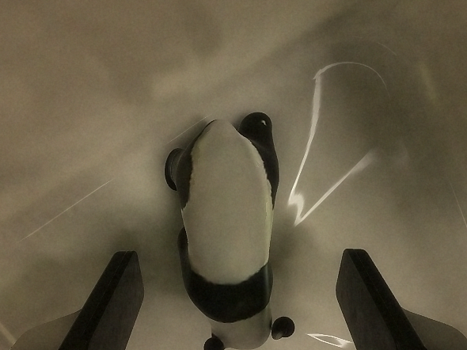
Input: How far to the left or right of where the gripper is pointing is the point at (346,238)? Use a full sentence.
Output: Centering the tool tip on the point at (346,238) calls for a sideways translation of 0.046 metres right.
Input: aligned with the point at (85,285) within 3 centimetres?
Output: no
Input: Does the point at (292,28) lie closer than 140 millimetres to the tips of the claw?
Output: yes
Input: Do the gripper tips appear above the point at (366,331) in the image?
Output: Yes.
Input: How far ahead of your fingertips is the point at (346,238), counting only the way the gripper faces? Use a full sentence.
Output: Depth-wise, along the approach, the point at (346,238) lies in front of the fingers by 0.018 metres.
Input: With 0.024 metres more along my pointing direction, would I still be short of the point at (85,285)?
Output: no
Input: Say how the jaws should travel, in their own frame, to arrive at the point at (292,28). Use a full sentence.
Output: Measured from the fingertips in gripper coordinates, the point at (292,28) lies 0.015 metres right, 0.074 metres up and 0.012 metres forward.
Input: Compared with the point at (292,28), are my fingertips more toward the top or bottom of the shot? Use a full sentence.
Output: The fingertips are closer to the bottom edge than the point at (292,28).
